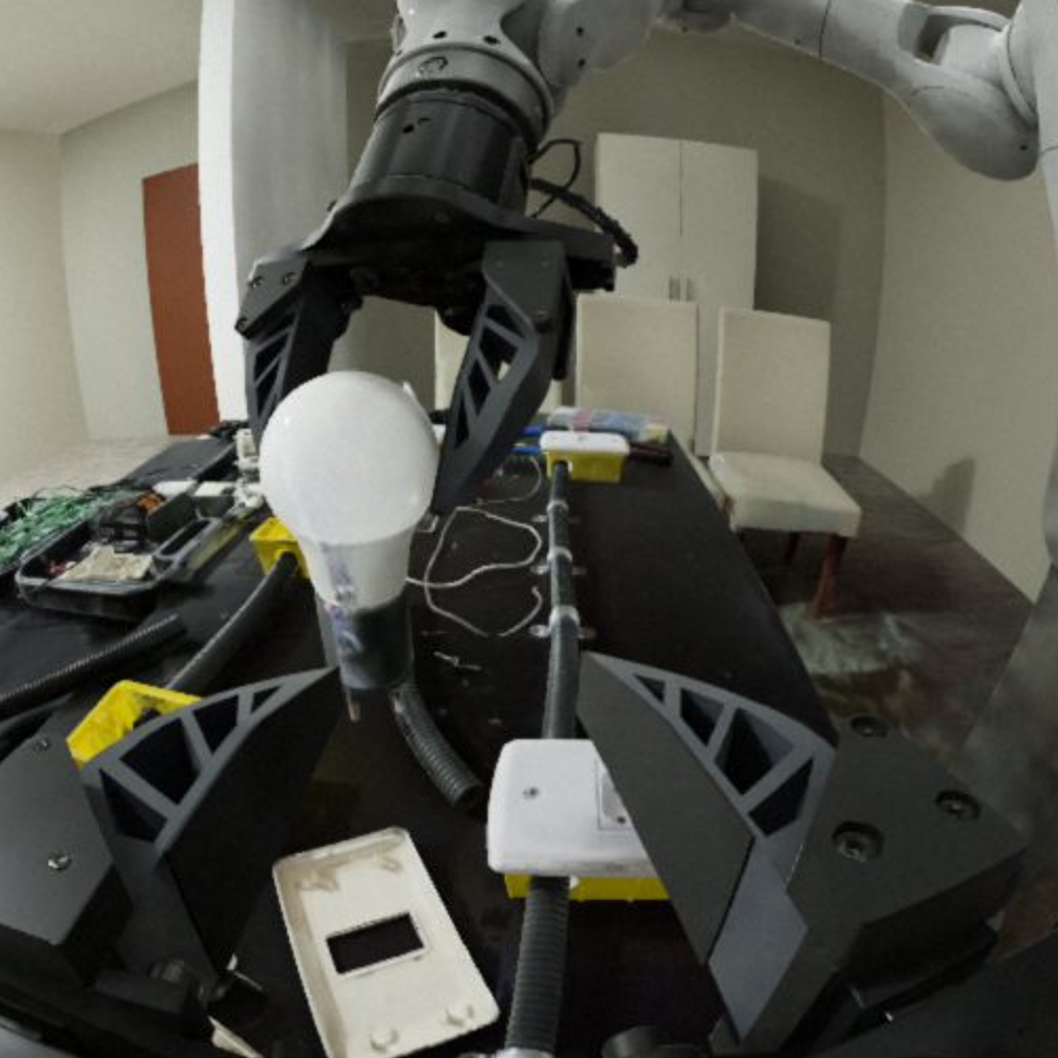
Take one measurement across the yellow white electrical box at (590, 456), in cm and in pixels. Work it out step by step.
Real size ≈ 10.0 cm
Edges: (547, 454), (622, 458)
Size in the image = √((622 − 547)² + (458 − 454)²) = 75 px
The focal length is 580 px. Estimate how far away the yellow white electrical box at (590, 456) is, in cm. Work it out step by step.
Distance = focal length × real size ÷ size in the image = 580 × 10.0 ÷ 75 = 77.3 cm
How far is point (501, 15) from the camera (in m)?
0.18
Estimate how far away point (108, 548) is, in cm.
53.1
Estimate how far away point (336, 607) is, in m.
0.19
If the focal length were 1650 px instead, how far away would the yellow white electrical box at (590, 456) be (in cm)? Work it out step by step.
Distance = focal length × real size ÷ size in the image = 1650 × 10.0 ÷ 75 = 220.0 cm
